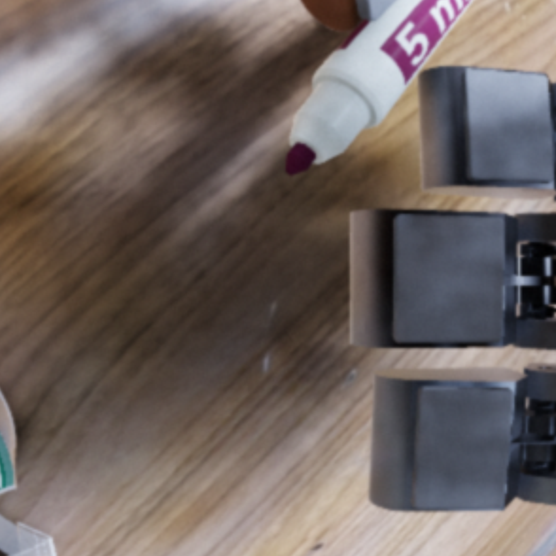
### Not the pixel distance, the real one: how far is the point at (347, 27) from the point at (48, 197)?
About 8.9 centimetres

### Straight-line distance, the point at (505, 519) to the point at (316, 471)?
About 14.0 centimetres

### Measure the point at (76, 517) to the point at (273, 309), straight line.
About 9.5 centimetres

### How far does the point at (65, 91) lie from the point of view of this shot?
About 14.5 centimetres

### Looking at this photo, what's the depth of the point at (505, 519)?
About 27.8 centimetres

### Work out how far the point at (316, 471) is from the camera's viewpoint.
About 21.0 centimetres

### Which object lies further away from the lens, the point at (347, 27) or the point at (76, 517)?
The point at (76, 517)

